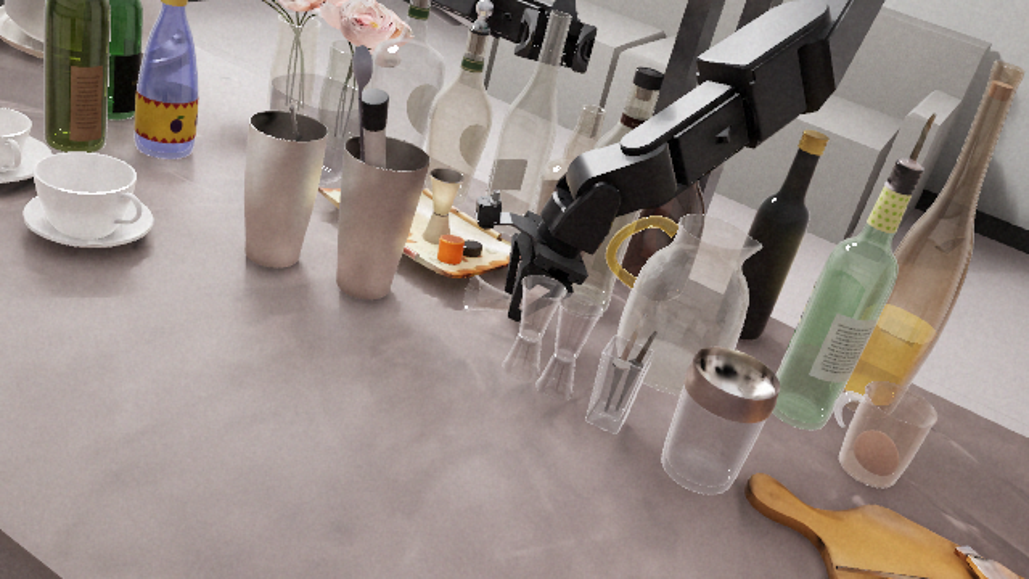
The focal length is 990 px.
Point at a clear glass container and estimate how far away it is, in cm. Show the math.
Location: (717, 452)
Edge pixels: (668, 429), (744, 462)
Size in pixels = sqrt((744 - 668)^2 + (462 - 429)^2) = 83 px
True size: about 7.7 cm
Depth = focal length * true size / size in pixels = 990 * 7.7 / 83 = 91.8 cm
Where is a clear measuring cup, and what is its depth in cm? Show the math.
Location: (889, 406)
Edge pixels: (846, 471), (903, 386)
Size in pixels = sqrt((903 - 846)^2 + (471 - 386)^2) = 102 px
True size: about 10.9 cm
Depth = focal length * true size / size in pixels = 990 * 10.9 / 102 = 105.8 cm
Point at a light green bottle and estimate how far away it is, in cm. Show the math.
Location: (846, 330)
Edge pixels: (788, 424), (910, 168)
Size in pixels = sqrt((910 - 788)^2 + (424 - 168)^2) = 284 px
True size: about 30.7 cm
Depth = focal length * true size / size in pixels = 990 * 30.7 / 284 = 107.0 cm
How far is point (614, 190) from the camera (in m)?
1.042
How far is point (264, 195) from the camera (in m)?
1.076
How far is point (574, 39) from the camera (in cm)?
142.7
